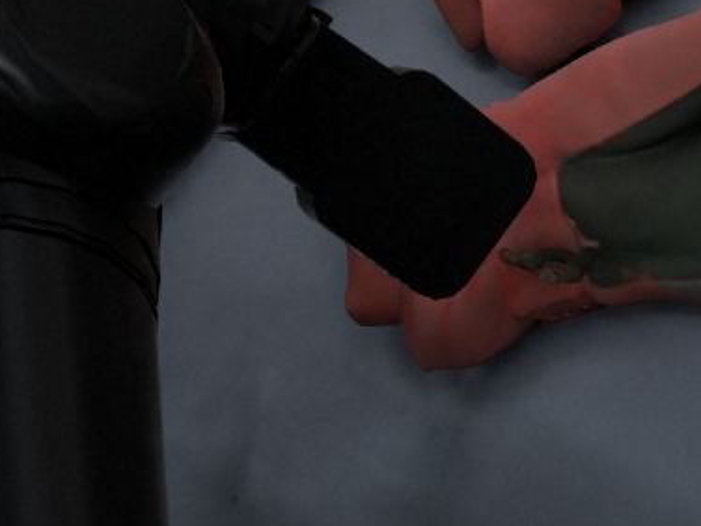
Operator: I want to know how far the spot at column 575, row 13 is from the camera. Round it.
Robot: 110 cm
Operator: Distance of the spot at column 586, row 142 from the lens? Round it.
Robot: 105 cm
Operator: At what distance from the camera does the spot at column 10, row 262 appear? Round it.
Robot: 67 cm
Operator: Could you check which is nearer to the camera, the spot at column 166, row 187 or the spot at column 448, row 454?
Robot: the spot at column 166, row 187
